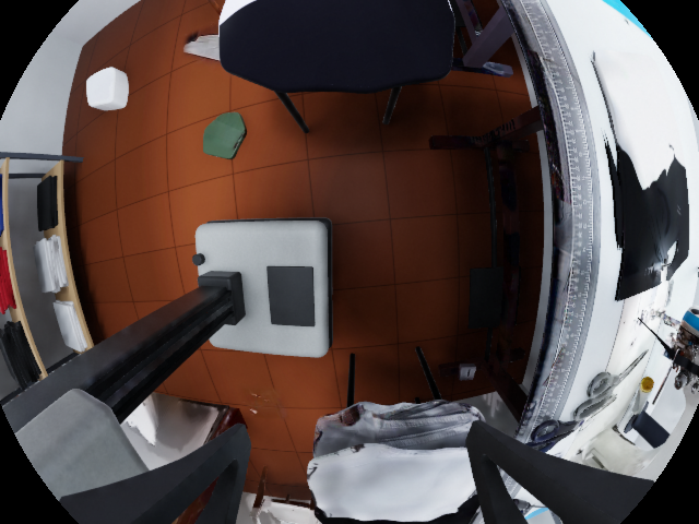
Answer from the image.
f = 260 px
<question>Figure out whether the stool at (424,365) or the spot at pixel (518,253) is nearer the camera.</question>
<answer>The spot at pixel (518,253)</answer>
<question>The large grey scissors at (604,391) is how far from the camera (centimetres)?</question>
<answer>About 21.7 centimetres</answer>
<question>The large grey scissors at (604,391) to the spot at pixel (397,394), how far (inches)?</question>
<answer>About 38.8 inches</answer>
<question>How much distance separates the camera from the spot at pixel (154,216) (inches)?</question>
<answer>About 38.0 inches</answer>
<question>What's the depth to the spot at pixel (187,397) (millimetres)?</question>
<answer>About 1164 millimetres</answer>
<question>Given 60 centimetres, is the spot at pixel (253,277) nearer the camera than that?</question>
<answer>No</answer>
